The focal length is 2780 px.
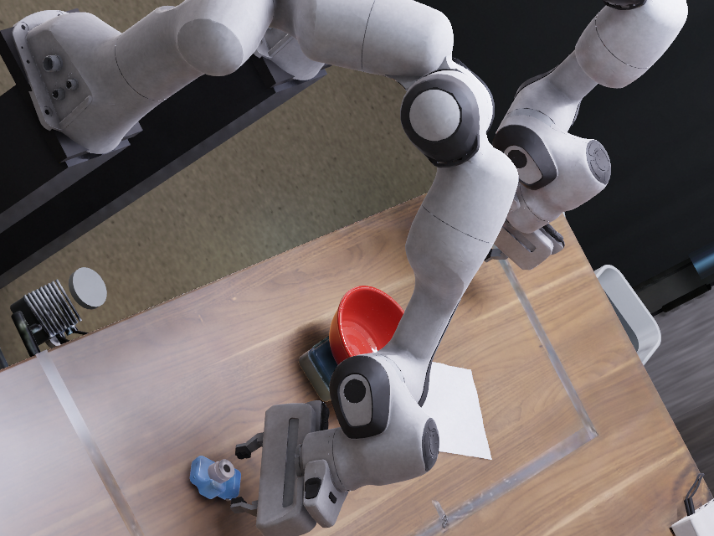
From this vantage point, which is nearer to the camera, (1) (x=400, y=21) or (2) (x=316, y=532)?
(1) (x=400, y=21)

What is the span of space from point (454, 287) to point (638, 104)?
7.273ft

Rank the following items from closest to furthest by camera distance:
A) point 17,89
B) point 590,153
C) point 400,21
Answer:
point 400,21, point 17,89, point 590,153

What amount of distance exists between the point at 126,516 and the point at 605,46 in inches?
38.88

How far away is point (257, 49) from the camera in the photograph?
4281 mm

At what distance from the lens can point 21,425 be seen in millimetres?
3652

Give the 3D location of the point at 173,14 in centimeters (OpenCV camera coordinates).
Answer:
(-24.6, -34.0, 373.5)

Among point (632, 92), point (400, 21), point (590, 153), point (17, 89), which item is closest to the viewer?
point (400, 21)

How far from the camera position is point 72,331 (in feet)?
14.887

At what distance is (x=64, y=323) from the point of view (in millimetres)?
4520

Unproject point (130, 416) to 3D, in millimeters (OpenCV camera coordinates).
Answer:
(-310, 203, 3799)

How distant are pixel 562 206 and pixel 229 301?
0.561 metres

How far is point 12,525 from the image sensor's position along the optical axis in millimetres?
3570

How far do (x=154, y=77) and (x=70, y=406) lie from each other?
18.42 inches

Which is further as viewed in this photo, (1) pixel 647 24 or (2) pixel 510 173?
(1) pixel 647 24

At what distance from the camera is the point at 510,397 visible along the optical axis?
14.449ft

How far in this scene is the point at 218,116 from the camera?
438.8cm

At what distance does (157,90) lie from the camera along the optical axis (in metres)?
3.837

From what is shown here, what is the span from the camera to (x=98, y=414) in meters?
3.758

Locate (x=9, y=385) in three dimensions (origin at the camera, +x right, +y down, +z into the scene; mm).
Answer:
(-458, 155, 3667)

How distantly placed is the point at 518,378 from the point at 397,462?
0.748 metres

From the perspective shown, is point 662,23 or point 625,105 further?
point 625,105

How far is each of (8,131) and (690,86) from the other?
2.183 meters
